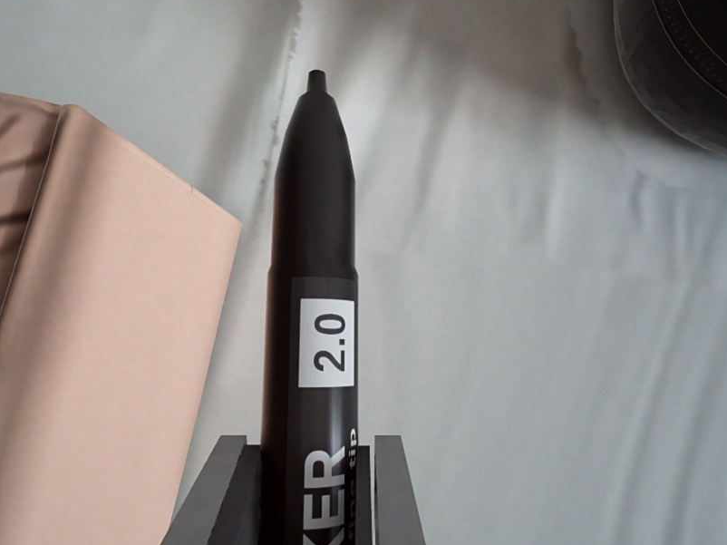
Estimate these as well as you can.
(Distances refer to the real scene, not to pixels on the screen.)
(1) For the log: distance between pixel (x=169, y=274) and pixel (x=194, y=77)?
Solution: about 110 millimetres
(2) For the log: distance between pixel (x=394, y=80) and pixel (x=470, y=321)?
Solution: about 110 millimetres
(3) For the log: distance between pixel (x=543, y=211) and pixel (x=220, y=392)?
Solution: about 151 millimetres
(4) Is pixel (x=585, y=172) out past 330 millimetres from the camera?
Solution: no
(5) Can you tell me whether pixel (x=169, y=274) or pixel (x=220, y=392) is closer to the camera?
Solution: pixel (x=169, y=274)
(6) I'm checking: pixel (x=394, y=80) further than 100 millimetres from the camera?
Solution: yes
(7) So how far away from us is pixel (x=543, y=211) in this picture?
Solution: about 214 millimetres
